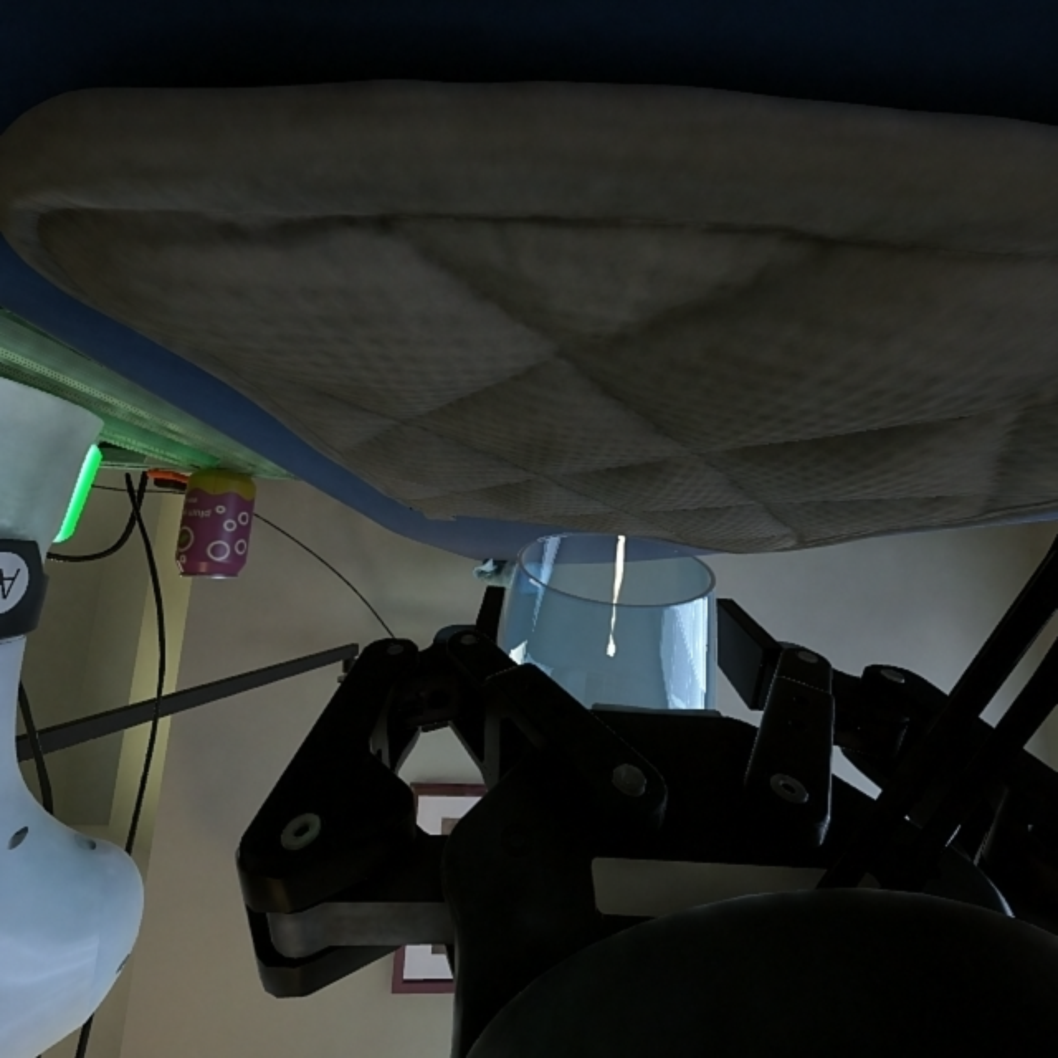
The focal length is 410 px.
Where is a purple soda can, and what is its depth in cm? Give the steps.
Position in the image: (217, 503)
Endpoints: (208, 578), (223, 471)
Apparent size = √((223 - 208)² + (578 - 471)²) = 108 px
Real size ≈ 11.6 cm
Distance from the camera = focal length · real size / apparent size = 410 · 11.6 / 108 = 44.0 cm
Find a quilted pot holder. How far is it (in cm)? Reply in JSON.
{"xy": [343, 257], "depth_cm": 4.5}
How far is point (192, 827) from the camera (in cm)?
90.3
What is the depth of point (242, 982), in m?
0.877
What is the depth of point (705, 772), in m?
0.075
